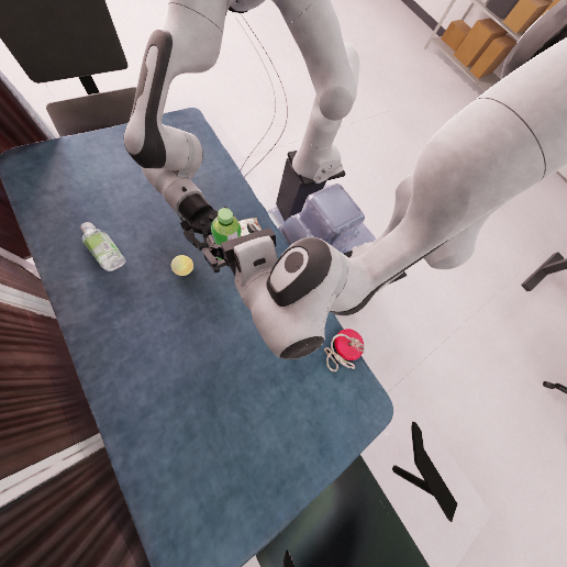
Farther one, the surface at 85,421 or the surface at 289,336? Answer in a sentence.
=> That would be the surface at 85,421.
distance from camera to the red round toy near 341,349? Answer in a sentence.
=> It's about 77.8 centimetres away.
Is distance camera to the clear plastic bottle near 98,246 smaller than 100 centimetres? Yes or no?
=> yes
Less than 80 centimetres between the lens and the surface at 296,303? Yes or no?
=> yes
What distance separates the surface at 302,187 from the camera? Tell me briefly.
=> About 101.0 centimetres.
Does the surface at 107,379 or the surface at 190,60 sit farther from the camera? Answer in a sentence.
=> That's the surface at 107,379.
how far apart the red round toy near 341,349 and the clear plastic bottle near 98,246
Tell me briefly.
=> approx 78.7 centimetres
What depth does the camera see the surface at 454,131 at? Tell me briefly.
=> Approximately 23.7 centimetres.
